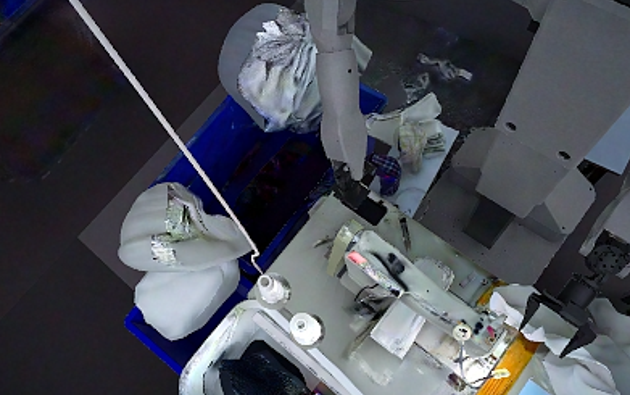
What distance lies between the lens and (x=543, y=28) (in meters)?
0.845

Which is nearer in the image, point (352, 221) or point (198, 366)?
point (352, 221)

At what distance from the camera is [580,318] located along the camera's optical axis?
3.260 ft

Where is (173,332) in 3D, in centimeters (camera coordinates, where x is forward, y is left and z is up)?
(160.4, 46.4, -44.1)

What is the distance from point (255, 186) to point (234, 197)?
0.772 feet

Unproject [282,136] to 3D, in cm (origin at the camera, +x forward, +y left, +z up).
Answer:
(249.7, 16.7, 30.0)

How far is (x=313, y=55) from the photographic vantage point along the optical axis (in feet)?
6.454

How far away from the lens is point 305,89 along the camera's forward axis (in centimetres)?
201.3

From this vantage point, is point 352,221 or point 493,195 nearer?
point 352,221

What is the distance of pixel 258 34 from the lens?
1905 mm

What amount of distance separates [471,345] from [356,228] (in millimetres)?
390

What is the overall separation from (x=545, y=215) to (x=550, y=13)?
1.150 meters

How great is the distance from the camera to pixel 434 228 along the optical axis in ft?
6.521

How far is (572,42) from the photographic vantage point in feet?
2.729

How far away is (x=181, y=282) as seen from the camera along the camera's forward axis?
5.319ft

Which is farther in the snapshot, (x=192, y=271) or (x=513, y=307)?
(x=192, y=271)

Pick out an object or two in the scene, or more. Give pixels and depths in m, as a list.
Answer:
- black cloth (271, 373): 1.444 m

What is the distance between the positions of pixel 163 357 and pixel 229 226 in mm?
510
